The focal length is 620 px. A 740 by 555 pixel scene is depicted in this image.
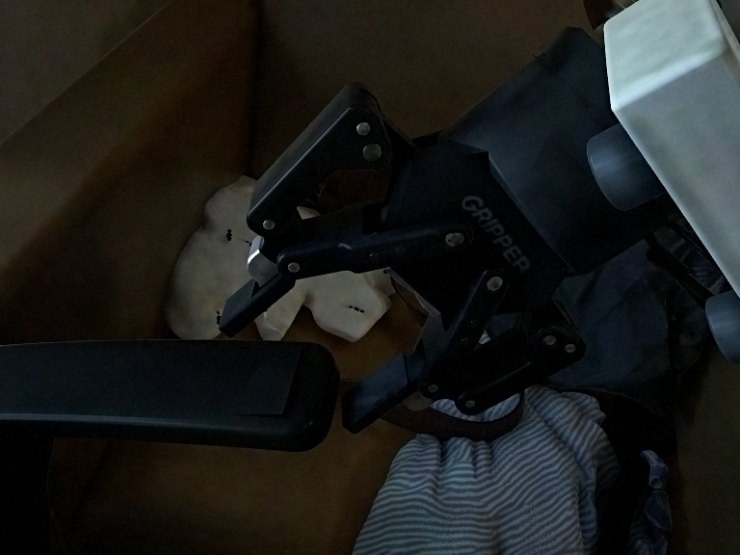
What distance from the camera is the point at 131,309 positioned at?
0.606 metres

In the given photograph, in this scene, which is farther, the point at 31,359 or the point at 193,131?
the point at 193,131

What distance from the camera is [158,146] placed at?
22.92 inches

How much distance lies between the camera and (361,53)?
30.71 inches

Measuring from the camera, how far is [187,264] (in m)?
0.699

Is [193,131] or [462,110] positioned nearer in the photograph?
[193,131]

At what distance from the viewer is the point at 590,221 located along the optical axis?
0.191 metres

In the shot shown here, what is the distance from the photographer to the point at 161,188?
60.9cm

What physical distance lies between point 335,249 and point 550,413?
1.496 ft

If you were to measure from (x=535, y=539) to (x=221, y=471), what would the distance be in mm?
303

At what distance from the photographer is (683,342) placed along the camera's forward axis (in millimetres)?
611

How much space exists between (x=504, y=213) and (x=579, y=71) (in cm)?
5.2

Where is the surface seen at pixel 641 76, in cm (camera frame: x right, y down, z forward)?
(4.9, -3.6, 11.3)

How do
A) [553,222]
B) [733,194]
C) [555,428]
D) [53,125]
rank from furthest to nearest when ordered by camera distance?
[555,428] → [53,125] → [553,222] → [733,194]

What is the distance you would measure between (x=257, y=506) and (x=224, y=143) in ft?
1.410

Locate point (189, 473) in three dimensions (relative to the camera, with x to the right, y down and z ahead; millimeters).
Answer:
(-178, 194, 614)

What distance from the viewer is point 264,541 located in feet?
1.901

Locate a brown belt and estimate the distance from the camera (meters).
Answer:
(426, 417), 0.599 meters
